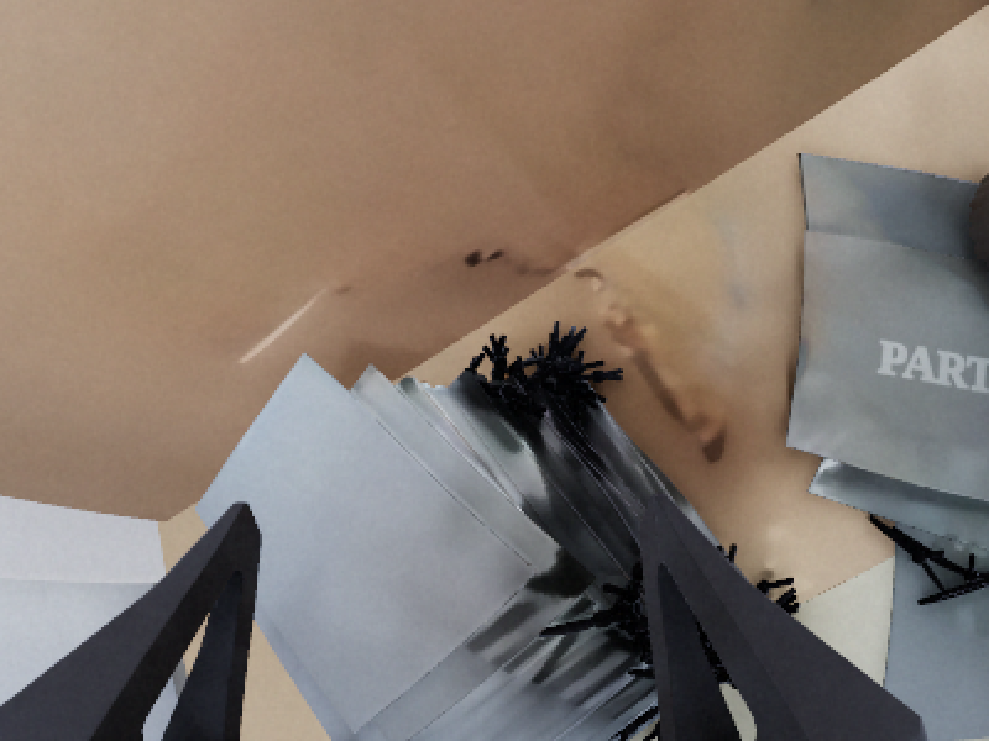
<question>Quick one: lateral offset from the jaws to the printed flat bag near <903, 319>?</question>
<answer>10.0 inches right</answer>
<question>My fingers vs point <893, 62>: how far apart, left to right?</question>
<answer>12.2 inches right</answer>
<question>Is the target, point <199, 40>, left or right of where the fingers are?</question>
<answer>left</answer>
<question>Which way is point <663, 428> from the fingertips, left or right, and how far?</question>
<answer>5.2 inches right</answer>
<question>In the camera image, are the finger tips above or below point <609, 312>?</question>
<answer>below</answer>
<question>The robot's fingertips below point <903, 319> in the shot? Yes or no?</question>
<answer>yes</answer>
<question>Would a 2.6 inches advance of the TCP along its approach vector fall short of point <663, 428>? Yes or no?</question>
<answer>yes</answer>
